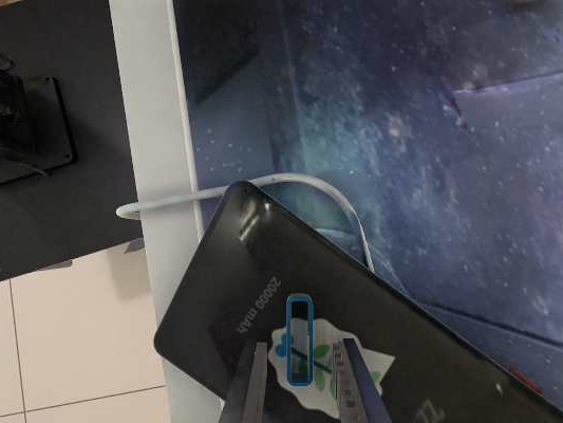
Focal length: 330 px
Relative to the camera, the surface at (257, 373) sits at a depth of 0.089 m.
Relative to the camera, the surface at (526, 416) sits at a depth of 0.118 m.
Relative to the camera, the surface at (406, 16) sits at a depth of 0.166 m.
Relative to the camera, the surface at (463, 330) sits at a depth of 0.153 m.
